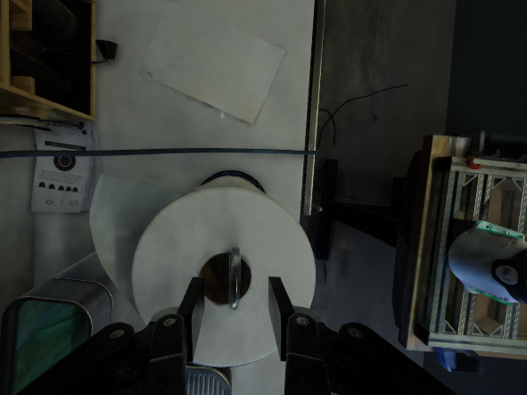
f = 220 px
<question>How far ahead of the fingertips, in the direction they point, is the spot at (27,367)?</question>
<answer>About 16.7 centimetres along the axis.</answer>
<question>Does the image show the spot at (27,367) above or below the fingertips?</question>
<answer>In the image, the spot at (27,367) is below the fingertips.</answer>
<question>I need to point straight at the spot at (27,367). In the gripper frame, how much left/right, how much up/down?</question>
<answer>You'd move 30.2 centimetres left and 20.9 centimetres down.</answer>
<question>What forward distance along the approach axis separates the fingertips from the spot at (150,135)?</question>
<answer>35.0 centimetres forward.</answer>
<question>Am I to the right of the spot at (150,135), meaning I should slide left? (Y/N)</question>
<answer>Y</answer>
